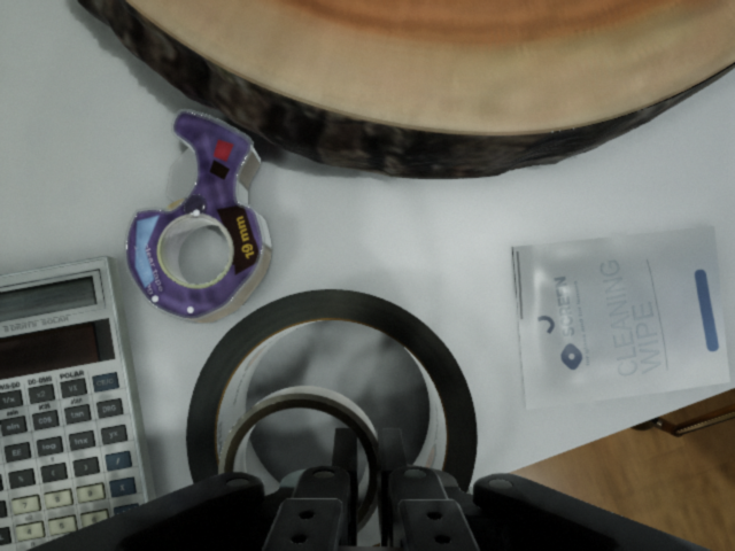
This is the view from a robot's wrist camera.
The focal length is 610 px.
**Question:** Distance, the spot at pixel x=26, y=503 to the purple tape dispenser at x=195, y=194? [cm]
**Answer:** 13.9

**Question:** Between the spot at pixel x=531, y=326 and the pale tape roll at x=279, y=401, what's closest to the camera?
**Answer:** pale tape roll at x=279, y=401

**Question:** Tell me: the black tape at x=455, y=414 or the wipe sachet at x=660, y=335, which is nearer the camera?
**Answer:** black tape

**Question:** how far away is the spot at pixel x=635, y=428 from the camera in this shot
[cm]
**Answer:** 95.1

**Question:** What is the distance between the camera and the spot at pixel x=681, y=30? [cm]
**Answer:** 19.4

